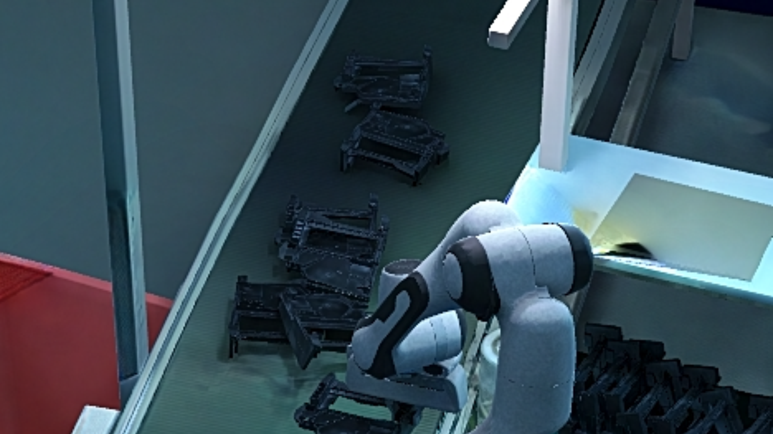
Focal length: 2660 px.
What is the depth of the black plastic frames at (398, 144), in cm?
513.2
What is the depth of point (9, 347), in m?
5.564
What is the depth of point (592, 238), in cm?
424.8
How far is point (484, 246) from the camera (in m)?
3.730
